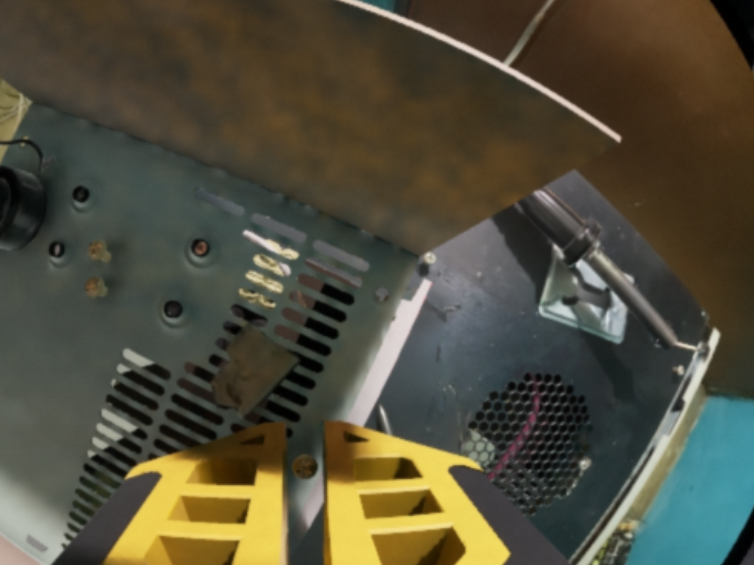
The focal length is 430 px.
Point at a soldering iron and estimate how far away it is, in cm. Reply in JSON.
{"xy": [545, 211], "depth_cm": 17.5}
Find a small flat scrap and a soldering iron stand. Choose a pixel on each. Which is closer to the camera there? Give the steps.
Small flat scrap: pixel (251, 379), depth ≈ 11.2 cm
Soldering iron stand: pixel (552, 304), depth ≈ 19.7 cm
Comparison: 11.2 < 19.7
Closer: small flat scrap
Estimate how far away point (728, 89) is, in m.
0.197
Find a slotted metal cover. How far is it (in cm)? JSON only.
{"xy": [6, 390], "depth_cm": 11.5}
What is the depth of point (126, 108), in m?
0.090
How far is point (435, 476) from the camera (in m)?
0.062
